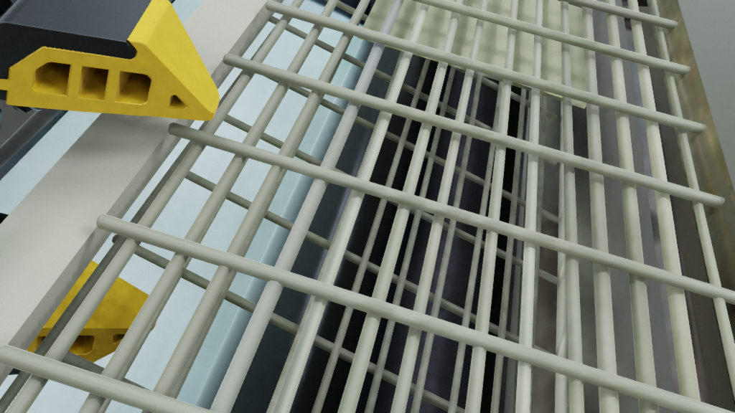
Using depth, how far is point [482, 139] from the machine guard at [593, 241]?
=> 5.9 cm
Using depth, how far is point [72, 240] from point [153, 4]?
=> 8.0 cm
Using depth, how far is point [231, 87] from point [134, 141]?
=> 12.0 cm
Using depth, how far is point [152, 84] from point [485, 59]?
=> 19.9 cm
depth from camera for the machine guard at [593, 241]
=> 29.4 cm
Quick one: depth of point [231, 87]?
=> 40.1 cm
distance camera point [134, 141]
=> 28.6 cm
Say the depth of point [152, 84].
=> 26.1 cm
